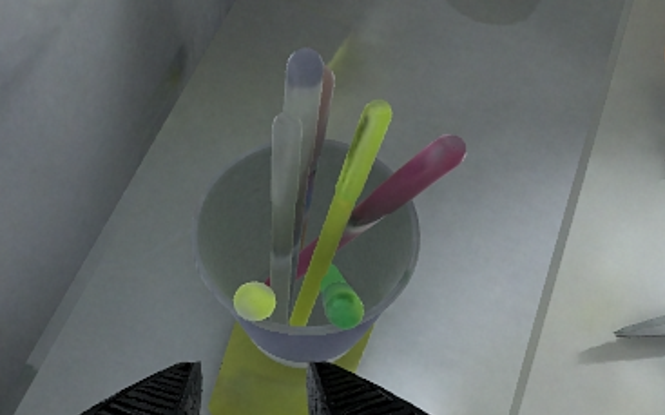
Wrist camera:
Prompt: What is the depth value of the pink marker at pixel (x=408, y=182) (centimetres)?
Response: The depth is 22.8 centimetres.

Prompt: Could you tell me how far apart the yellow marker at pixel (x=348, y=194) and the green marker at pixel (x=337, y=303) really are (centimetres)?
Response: roughly 4.5 centimetres

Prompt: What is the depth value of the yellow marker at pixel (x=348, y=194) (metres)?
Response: Depth: 0.238 metres.

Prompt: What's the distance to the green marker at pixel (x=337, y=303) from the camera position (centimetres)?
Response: Around 21.2 centimetres.

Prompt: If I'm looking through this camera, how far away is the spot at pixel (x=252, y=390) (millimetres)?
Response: I'd say 300 millimetres.

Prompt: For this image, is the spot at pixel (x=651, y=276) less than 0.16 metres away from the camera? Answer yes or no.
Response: No

